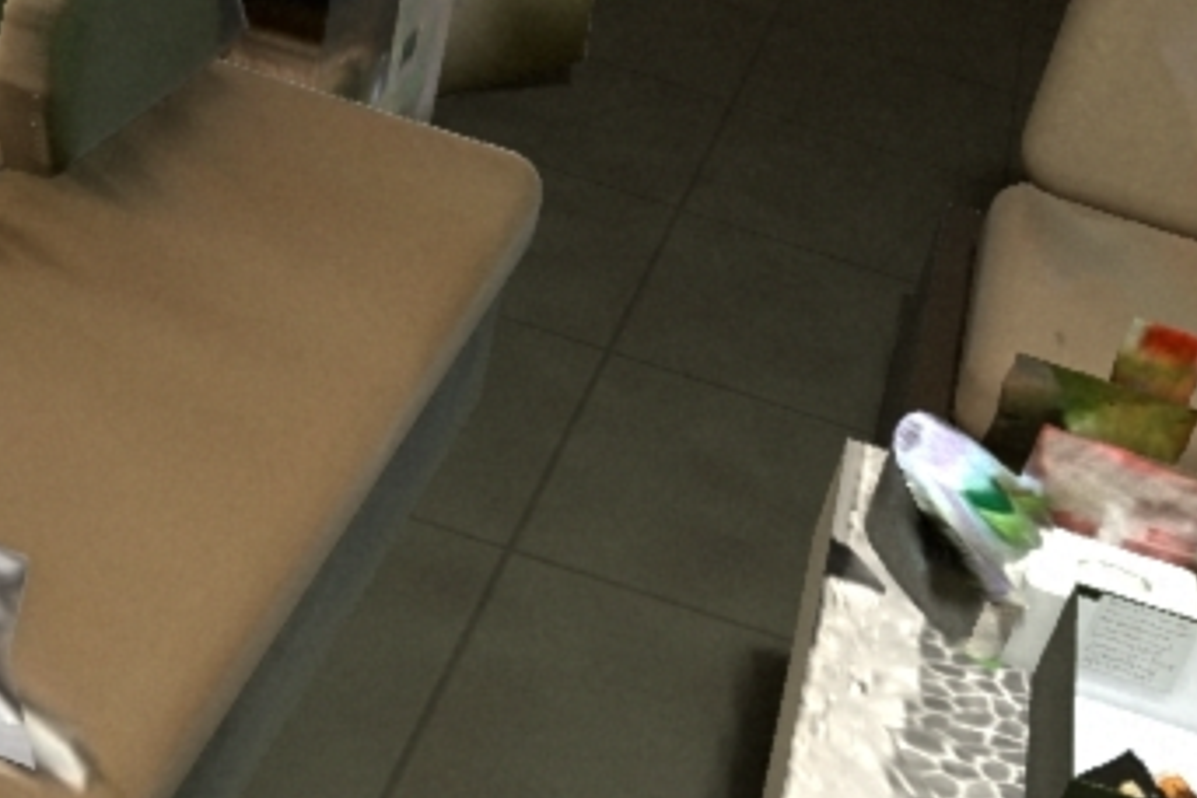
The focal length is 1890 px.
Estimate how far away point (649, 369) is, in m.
2.981
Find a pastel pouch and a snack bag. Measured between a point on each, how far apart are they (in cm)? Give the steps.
Pastel pouch: pixel (960, 568), depth ≈ 177.6 cm
Snack bag: pixel (1132, 509), depth ≈ 180.1 cm
Offset across the image ≈ 17.6 cm
Depth offset = 180.1 − 177.6 = 2.5 cm
Total distance = √(offset across the image² + depth offset²) = √(17.6² + 2.5²) = 17.8 cm
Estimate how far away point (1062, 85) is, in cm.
271.1
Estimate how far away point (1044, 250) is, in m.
2.605
